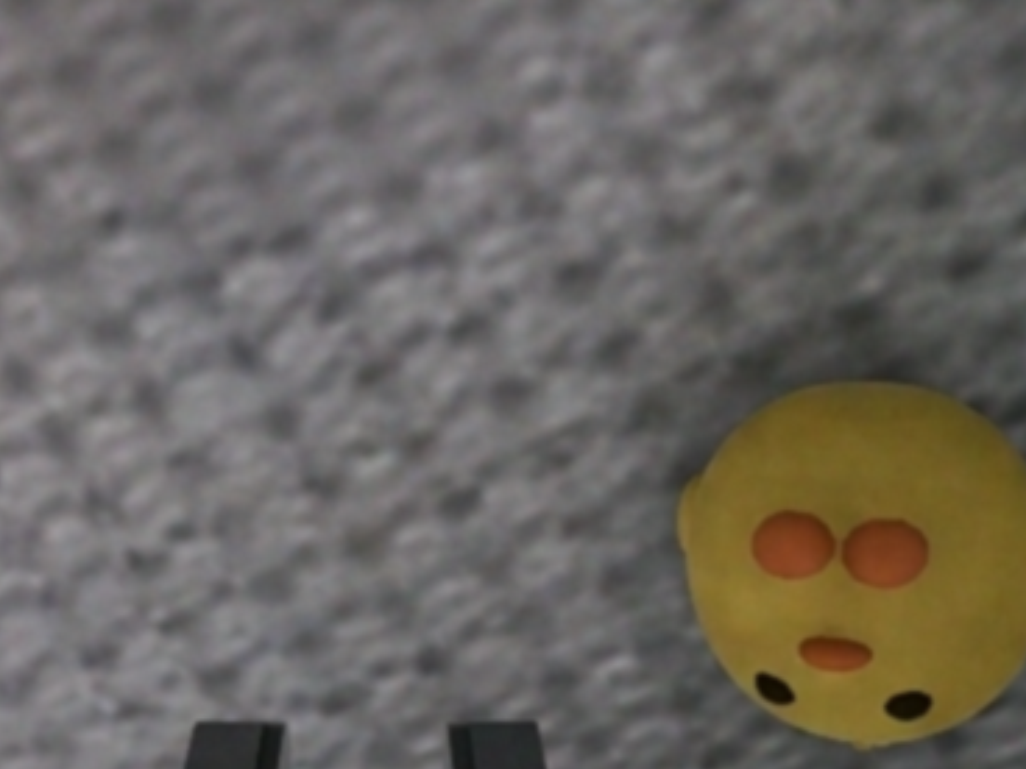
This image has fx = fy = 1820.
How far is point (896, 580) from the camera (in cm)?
15.7
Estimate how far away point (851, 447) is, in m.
0.162
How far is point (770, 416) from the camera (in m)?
0.170
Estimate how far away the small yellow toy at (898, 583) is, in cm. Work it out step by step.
Actual size: about 3.4 cm
Edge pixels: (727, 440), (1011, 677)
Size in the image = sqrt((1011 - 727)^2 + (677 - 440)^2) = 370 px
Depth = focal length * actual size / size in the image = 1820 * 3.4 / 370 = 16.7 cm
